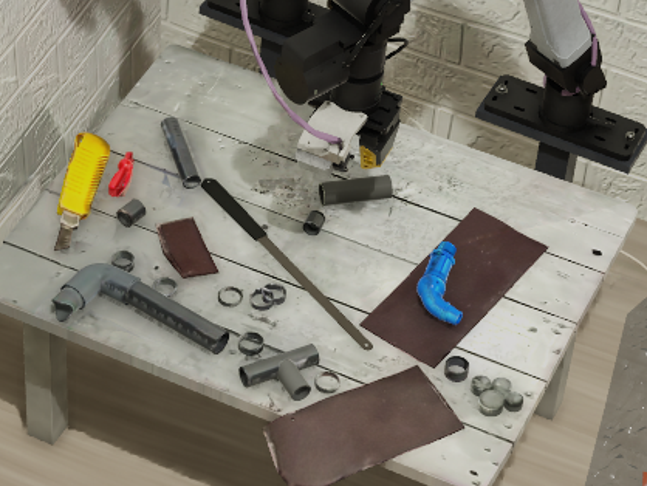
Q: If you measured from the camera, would the brown sandpaper sheet at <366, 410> or pixel <277, 51> be closer? Reply in plain English.
A: Between the brown sandpaper sheet at <366, 410> and pixel <277, 51>, the one closer to the camera is the brown sandpaper sheet at <366, 410>.
Q: How much is the distance from the brown sandpaper sheet at <366, 410> to the gray pipe at <133, 290>? Give it in m. Reply in plain English.
A: A straight line from the brown sandpaper sheet at <366, 410> to the gray pipe at <133, 290> would be 0.30 metres long.
Q: Depth check: is pixel <383, 28> in front of pixel <101, 441> from the camera's point of view? True or false?
A: true
Q: From this vantage point, how far off is the gray pipe at <133, 290>? Give it in m. Reply in plain English.
A: The distance between the lens and the gray pipe at <133, 290> is 2.56 metres.
Q: Tell me the distance from the camera to pixel <99, 347>. Give it in m. Reply in plain English.
A: The image puts pixel <99, 347> at a depth of 2.55 metres.
Q: what is distance of pixel <290, 90> to the camera
Give it in m. Reply in plain English.
A: Pixel <290, 90> appears at a camera distance of 2.41 metres.
Q: Give the 3D distance separating pixel <99, 347> and pixel <383, 28>. Give it in m. Reply in plain English.
A: Straight-line distance, pixel <99, 347> to pixel <383, 28>: 0.50 metres.
Q: How far from the camera would you say pixel <110, 123> is? Give it in m. Reply in plain English.
A: The camera depth at pixel <110, 123> is 2.80 metres.
